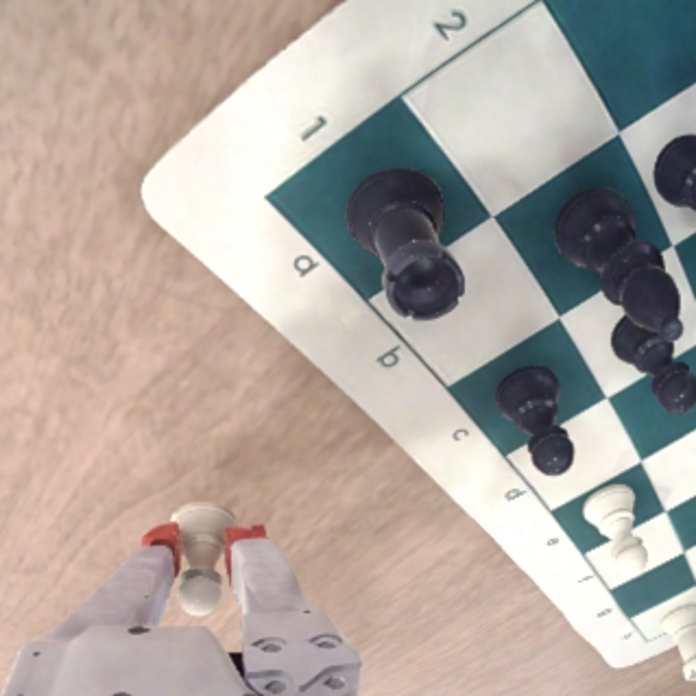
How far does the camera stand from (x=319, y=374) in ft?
0.62

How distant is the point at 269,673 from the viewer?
103 millimetres

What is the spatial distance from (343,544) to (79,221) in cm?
14.8

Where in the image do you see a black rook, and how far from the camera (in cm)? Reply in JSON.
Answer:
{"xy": [411, 199], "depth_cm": 14.8}

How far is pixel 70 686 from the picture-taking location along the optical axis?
0.10 m

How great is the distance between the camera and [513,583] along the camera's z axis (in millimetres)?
269

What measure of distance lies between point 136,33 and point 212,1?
0.02 m

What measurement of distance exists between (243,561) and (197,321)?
63 millimetres

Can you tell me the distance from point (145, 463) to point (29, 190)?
0.10 meters

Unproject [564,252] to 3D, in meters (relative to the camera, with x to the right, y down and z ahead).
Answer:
(0.055, -0.025, 0.167)

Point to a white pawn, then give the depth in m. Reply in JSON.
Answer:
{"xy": [195, 518], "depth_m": 0.183}

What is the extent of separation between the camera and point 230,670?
0.10 meters

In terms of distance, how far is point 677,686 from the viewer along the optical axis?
378 millimetres

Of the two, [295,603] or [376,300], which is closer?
[295,603]

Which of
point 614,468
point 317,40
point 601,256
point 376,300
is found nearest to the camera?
point 317,40

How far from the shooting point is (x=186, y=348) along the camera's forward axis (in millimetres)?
180

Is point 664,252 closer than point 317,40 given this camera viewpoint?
No

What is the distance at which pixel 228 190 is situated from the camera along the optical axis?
0.15m

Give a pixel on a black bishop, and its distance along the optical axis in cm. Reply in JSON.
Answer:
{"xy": [642, 297], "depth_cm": 13.5}

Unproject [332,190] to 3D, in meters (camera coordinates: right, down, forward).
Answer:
(-0.003, -0.036, 0.154)
